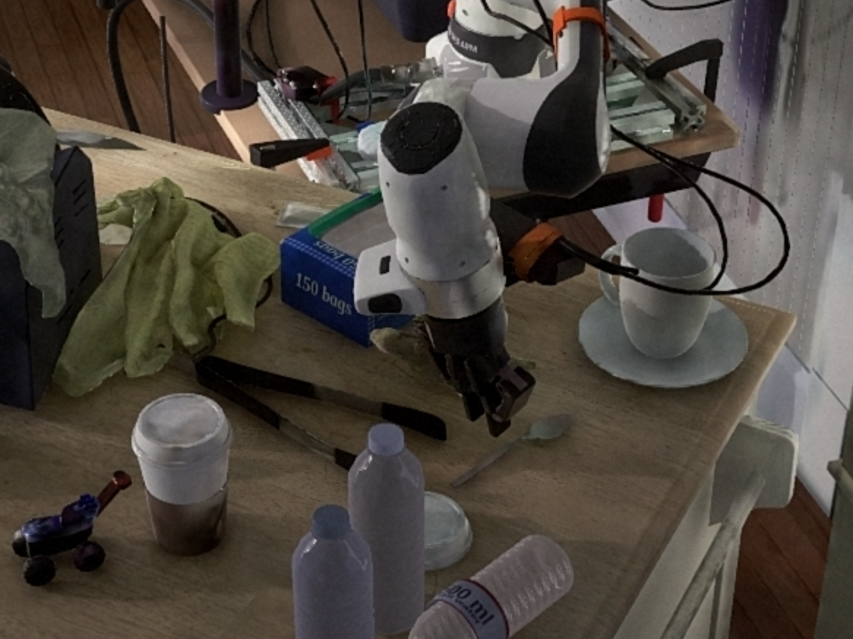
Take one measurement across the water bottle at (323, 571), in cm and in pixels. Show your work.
Real span ≈ 6.2 cm
Edges: (292, 573), (372, 570)
Span in pixels = √((372 - 292)² + (573 - 570)²) = 80 px
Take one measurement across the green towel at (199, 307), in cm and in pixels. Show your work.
Real span ≈ 16.0 cm
Edges: (101, 282), (254, 321)
Span in pixels = √((254 - 101)² + (321 - 282)²) = 158 px
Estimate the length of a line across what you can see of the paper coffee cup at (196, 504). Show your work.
Real span ≈ 6.8 cm
Edges: (149, 509), (226, 501)
Span in pixels = √((226 - 149)² + (509 - 501)²) = 77 px
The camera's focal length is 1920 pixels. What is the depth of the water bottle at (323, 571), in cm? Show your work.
Distance = focal length · real span / span in pixels = 1920 · 6.2 / 80 = 148.8 cm
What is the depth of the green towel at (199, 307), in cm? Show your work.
Distance = focal length · real span / span in pixels = 1920 · 16.0 / 158 = 194.4 cm
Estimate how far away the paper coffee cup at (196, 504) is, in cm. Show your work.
Distance = focal length · real span / span in pixels = 1920 · 6.8 / 77 = 169.6 cm
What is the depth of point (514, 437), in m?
1.85
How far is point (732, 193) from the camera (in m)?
3.32
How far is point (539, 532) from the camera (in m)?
1.74
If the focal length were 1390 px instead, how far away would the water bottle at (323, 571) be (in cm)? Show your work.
Distance = focal length · real span / span in pixels = 1390 · 6.2 / 80 = 107.7 cm
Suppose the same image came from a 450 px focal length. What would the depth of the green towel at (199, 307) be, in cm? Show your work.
Distance = focal length · real span / span in pixels = 450 · 16.0 / 158 = 45.6 cm
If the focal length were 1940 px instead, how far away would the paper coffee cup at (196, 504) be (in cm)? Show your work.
Distance = focal length · real span / span in pixels = 1940 · 6.8 / 77 = 171.3 cm
